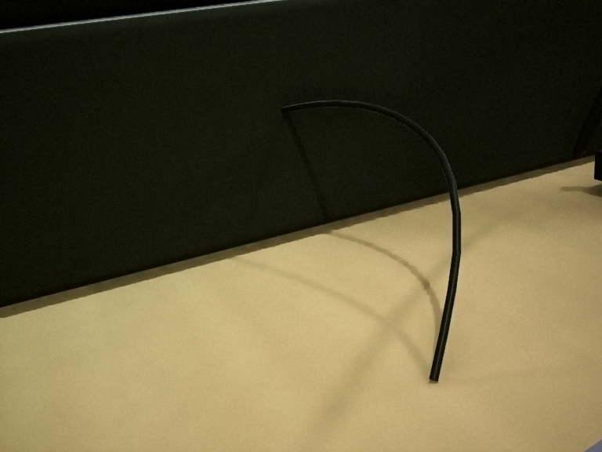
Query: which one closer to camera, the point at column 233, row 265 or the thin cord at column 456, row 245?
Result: thin cord at column 456, row 245
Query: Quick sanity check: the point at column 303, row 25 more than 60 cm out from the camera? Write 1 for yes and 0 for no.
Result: 0
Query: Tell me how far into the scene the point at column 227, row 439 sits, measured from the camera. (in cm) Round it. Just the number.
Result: 16
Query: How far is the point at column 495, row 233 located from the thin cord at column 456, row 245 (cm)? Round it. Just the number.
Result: 8
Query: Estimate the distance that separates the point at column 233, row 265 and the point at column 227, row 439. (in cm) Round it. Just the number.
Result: 11
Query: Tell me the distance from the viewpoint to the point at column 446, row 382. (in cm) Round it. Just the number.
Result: 17
